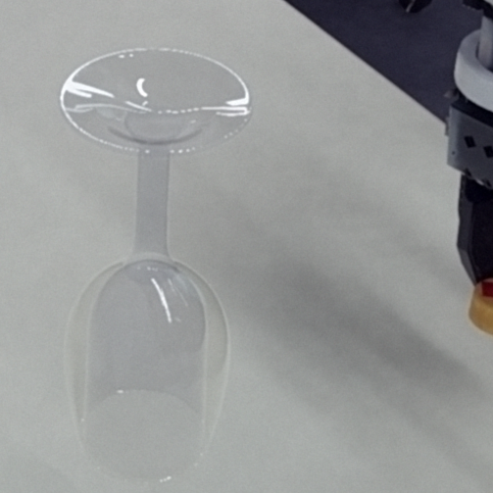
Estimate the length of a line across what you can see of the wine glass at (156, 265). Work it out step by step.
True span ~ 18.3 cm
Endpoints: (156, 48), (156, 483)
Span in pixels = 483 - 48 = 435 px
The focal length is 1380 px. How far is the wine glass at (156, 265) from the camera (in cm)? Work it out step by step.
Depth = focal length * true span / span in pixels = 1380 * 18.3 / 435 = 58.1 cm
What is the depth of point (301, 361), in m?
0.64
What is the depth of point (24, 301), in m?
0.68
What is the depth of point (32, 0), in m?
0.91
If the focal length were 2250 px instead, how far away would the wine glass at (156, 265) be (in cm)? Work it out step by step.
Depth = focal length * true span / span in pixels = 2250 * 18.3 / 435 = 94.7 cm
